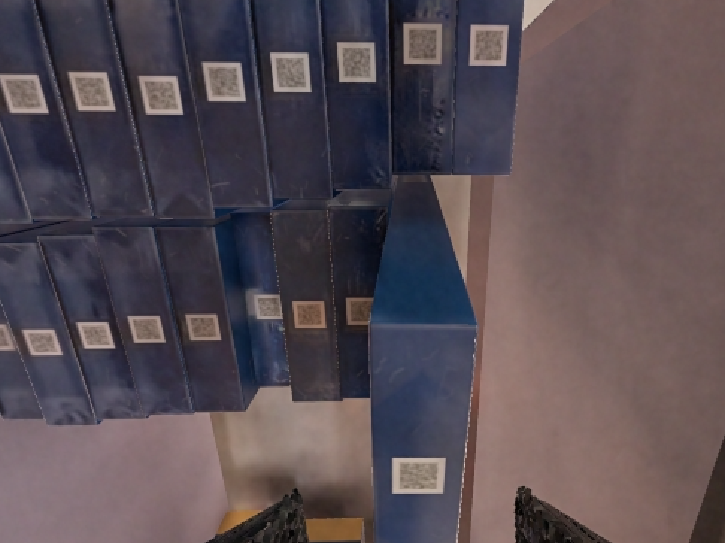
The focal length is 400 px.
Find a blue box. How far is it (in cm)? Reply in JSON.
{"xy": [300, 328], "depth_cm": 19.3}
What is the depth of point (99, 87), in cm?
15.8
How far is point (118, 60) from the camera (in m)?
0.155
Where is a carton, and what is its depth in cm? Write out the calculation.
Location: (288, 32)
Edges: (258, 65), (323, 58)
Size in the image = sqrt((323 - 258)^2 + (65 - 58)^2) = 65 px
Actual size ≈ 2.6 cm
Depth = focal length * actual size / size in the image = 400 * 2.6 / 65 = 16.0 cm
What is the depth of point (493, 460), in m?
0.458
